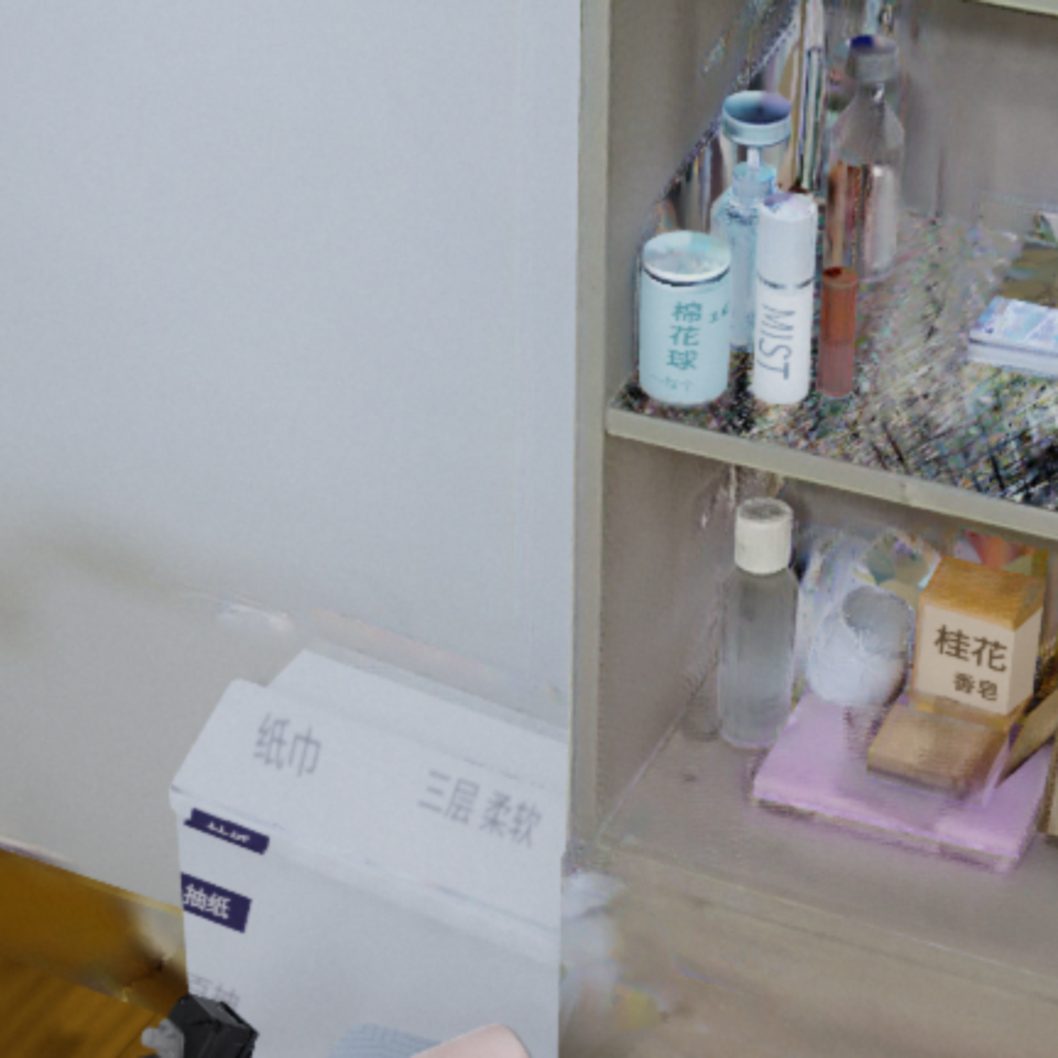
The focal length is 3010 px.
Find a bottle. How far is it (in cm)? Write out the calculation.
Pixel: (750, 699)
Opposite edges: (720, 620), (795, 623)
Size in the image = √((795 - 720)² + (623 - 620)²) = 75 px
Actual size ≈ 4.7 cm
Distance = focal length × actual size / size in the image = 3010 × 4.7 / 75 = 188.6 cm
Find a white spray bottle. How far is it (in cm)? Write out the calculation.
Pixel: (794, 221)
Opposite edges: (778, 403), (789, 193)
Size in the image = √((789 - 778)² + (403 - 193)²) = 210 px
Actual size ≈ 12.2 cm
Distance = focal length × actual size / size in the image = 3010 × 12.2 / 210 = 174.9 cm
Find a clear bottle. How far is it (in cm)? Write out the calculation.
Pixel: (855, 157)
Opposite edges: (830, 156), (901, 161)
Size in the image = √((901 - 830)² + (161 - 156)²) = 71 px
Actual size ≈ 4.2 cm
Distance = focal length × actual size / size in the image = 3010 × 4.2 / 71 = 178.1 cm
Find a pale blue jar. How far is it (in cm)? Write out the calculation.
Pixel: (669, 273)
Opposite edges: (685, 230), (685, 408)
Size in the image = 408 - 230 = 178 px
Actual size ≈ 9.9 cm
Distance = focal length × actual size / size in the image = 3010 × 9.9 / 178 = 167.4 cm
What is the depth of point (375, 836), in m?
1.979
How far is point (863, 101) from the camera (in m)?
1.754
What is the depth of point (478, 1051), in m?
1.474
